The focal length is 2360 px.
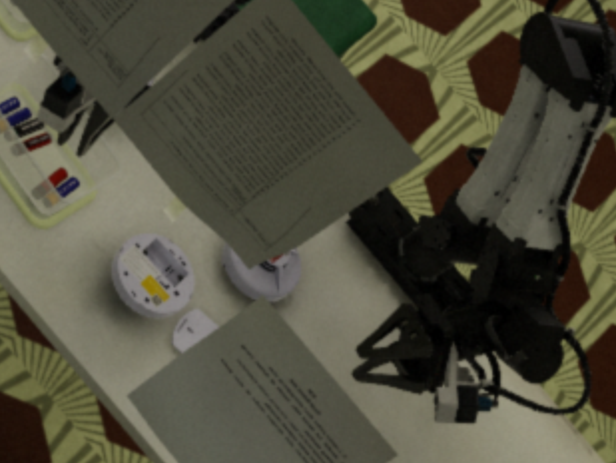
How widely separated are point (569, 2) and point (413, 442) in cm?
175.2

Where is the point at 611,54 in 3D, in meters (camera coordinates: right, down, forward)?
(0.326, -0.190, 2.553)

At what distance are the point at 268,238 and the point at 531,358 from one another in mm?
491

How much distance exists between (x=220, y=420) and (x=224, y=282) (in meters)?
0.33

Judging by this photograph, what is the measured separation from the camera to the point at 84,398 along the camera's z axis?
3436mm

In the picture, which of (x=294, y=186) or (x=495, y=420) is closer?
(x=294, y=186)

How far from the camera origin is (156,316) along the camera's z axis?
2598mm

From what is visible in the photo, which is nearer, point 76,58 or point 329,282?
point 76,58

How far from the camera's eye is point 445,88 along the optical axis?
4081 millimetres

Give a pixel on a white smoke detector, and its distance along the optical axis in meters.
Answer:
[164, 286], 2.609 meters

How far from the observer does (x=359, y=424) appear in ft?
7.49

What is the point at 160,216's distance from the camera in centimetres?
269.7

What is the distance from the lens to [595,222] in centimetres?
413.7

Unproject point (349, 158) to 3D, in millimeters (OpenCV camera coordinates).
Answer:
(37, -65, 2103)

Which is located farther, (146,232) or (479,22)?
(479,22)

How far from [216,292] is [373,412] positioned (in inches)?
9.22

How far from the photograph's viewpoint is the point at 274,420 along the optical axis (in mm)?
2358

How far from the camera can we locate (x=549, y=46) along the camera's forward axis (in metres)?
2.59
